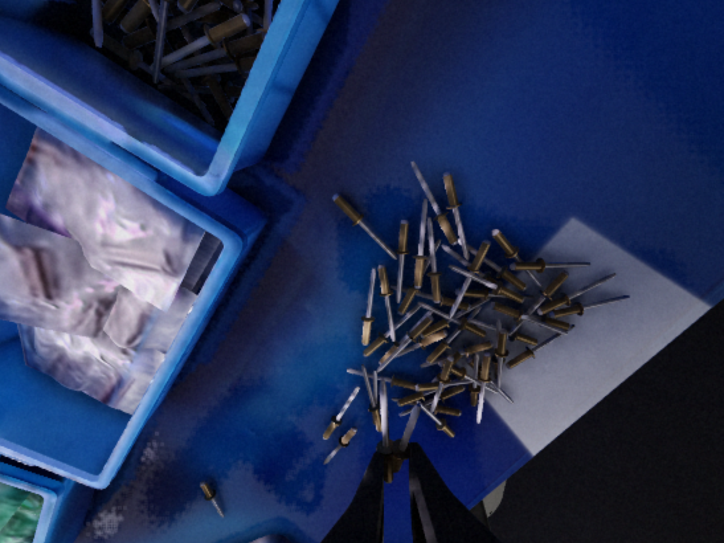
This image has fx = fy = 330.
the rivet at (191, 0) L/R of the gripper: Left
the spot at pixel (363, 245) lateral side relative to the gripper: Left
jaw alignment to the loose rivet at (403, 235): 0.4 centimetres right / 7.4 centimetres up
required vertical end effector shift to the rivet at (191, 0), wrist frame: 15.4 centimetres up
lateral and vertical gripper move to the spot at pixel (352, 138): 1.8 centimetres left / 11.5 centimetres up
